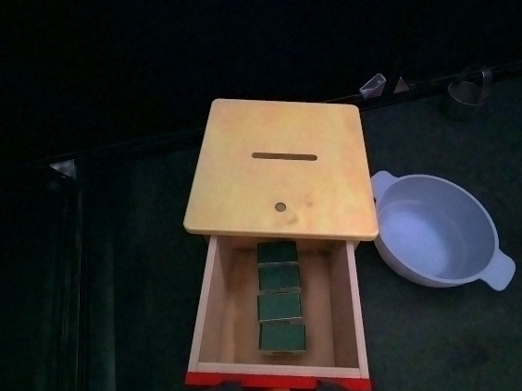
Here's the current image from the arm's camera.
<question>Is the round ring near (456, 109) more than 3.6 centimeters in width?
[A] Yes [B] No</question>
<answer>A</answer>
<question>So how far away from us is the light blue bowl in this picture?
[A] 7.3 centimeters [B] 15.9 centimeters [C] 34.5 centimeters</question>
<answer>C</answer>
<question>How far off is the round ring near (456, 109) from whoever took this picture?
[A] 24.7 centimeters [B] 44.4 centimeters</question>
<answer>B</answer>
